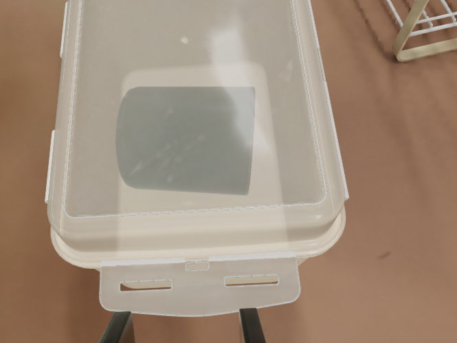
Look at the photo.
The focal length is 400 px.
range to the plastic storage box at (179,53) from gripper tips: 0.138 m
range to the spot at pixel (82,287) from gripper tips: 0.167 m
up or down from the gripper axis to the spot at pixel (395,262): down
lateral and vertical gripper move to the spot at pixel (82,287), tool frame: 0.087 m left, 0.040 m down
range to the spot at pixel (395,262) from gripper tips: 0.205 m
